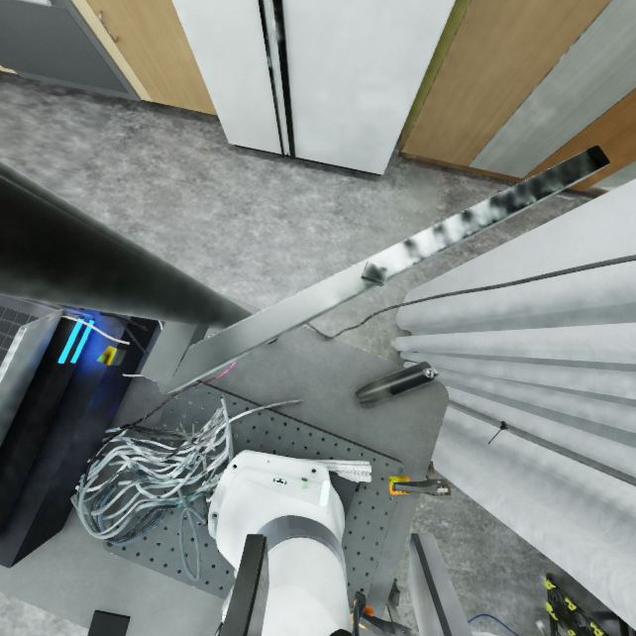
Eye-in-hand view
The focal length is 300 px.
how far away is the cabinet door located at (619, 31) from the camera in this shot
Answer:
Approx. 80.8 cm.
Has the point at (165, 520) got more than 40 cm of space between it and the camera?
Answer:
Yes.
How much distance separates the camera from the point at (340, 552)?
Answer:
Approx. 40.3 cm.
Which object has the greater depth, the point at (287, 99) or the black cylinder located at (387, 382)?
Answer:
The point at (287, 99).
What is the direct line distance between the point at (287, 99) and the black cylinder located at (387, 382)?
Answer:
Approx. 120.1 cm.
